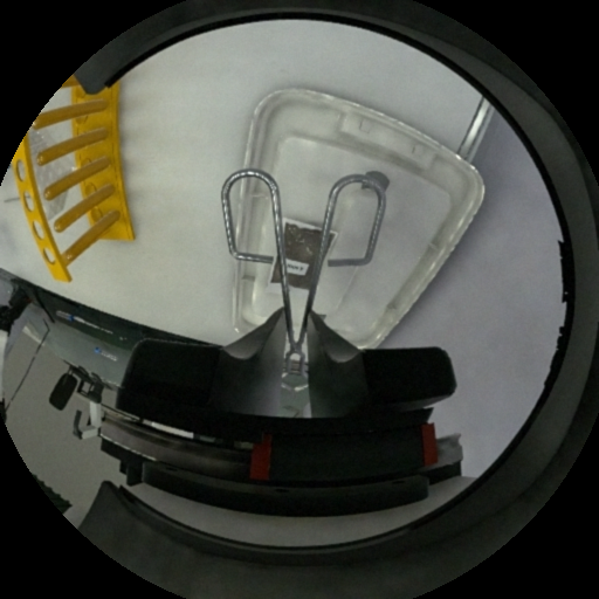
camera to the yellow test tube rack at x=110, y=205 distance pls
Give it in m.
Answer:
0.170 metres
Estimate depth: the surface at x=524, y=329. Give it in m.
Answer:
0.108 metres
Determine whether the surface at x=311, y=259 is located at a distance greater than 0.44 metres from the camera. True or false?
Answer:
False
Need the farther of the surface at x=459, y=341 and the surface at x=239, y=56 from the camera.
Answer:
The surface at x=459, y=341
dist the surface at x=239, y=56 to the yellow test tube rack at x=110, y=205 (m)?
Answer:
0.204 metres
